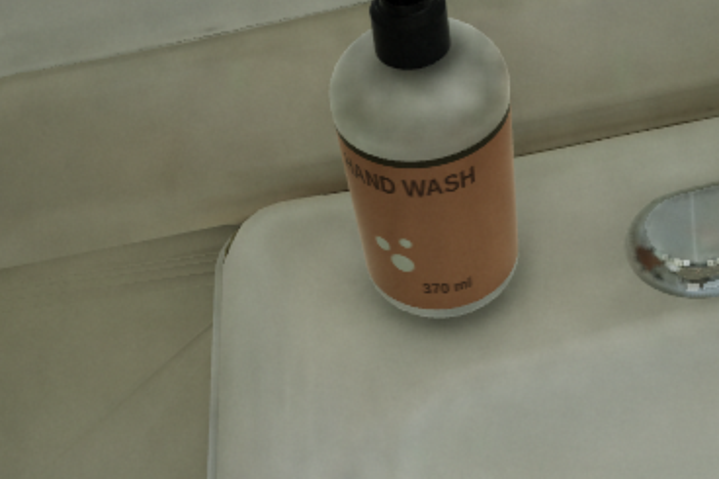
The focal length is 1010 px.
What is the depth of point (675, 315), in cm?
41.4
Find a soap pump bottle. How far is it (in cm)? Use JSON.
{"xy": [444, 221], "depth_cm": 37.9}
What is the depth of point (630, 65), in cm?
48.9
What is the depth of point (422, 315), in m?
0.425
